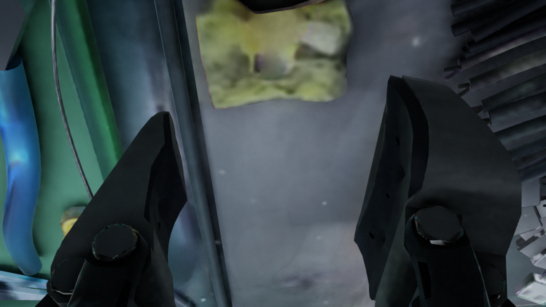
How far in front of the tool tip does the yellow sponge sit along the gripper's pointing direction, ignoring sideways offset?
1.5 centimetres
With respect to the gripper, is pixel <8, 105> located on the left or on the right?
left
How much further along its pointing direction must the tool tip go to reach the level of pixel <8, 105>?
1.1 centimetres
